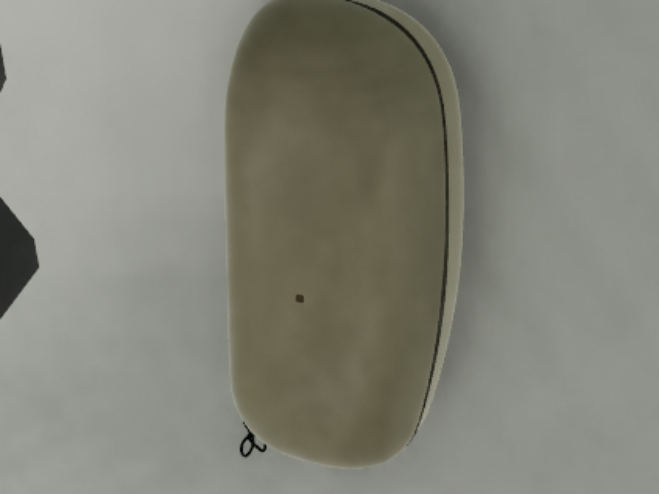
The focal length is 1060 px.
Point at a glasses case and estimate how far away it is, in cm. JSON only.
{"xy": [354, 236], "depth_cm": 31.9}
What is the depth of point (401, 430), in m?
0.367
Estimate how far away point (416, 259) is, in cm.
32.8
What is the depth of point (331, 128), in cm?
30.9
